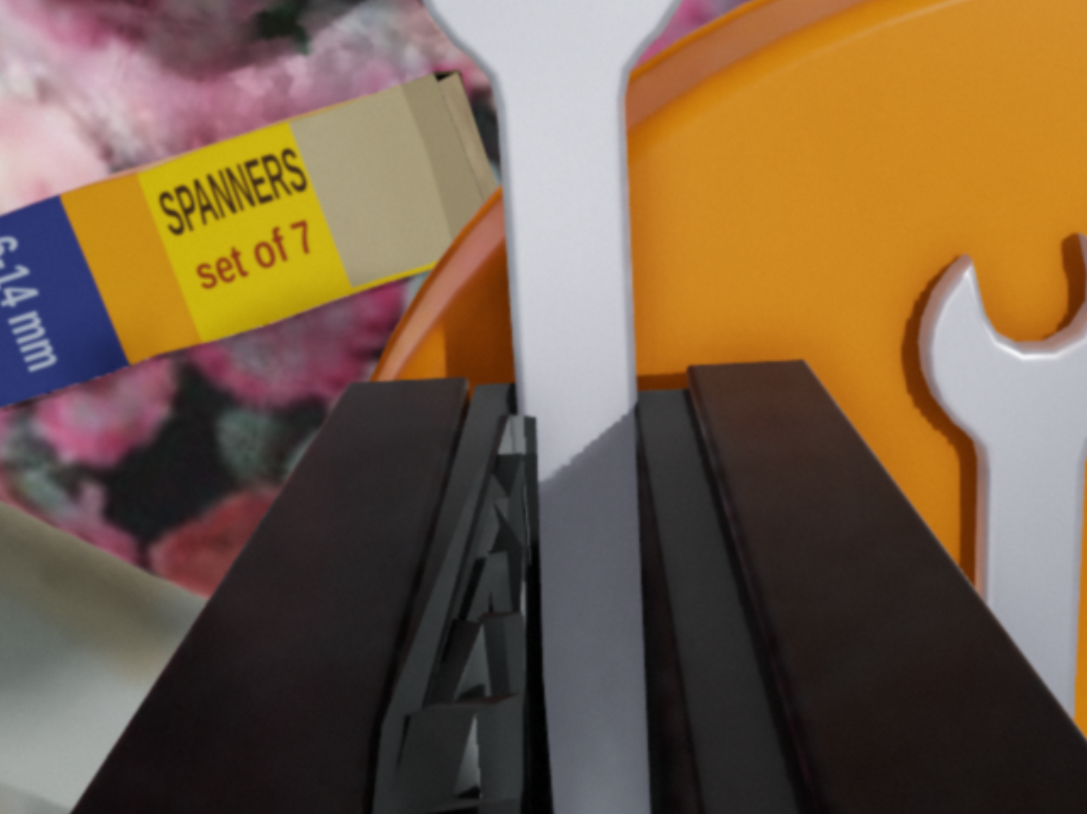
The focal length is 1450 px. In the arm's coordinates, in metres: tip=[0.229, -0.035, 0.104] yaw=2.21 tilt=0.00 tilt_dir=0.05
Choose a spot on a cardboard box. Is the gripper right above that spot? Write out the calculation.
Cardboard box: at (66, 292)
Spot straight below the gripper: (587, 564)
Error right in the image: about -0.102 m
Error up in the image: about -0.021 m (as if seen from straight overhead; perspective puts the point's pixel above the landing spot)
Image right, in the arm's axes = (cos(yaw), sin(yaw)) = (cos(2.21), sin(2.21)) = (-0.597, 0.803)
Image up, in the arm's axes = (-sin(yaw), cos(yaw)) = (-0.803, -0.597)
Move = error right * image right + error up * image up = -0.102 * (-0.597, 0.803) + (-0.021) * (-0.803, -0.597) = (0.078, -0.069) m
Goal = tip + move = (0.229, -0.035) + (0.078, -0.069) = (0.307, -0.104) m
Length of the move = sqrt(0.078^2 + (-0.069)^2) = 0.104 m
Lined up (within 0.02 m)? 0.104 >= 0.02, so no
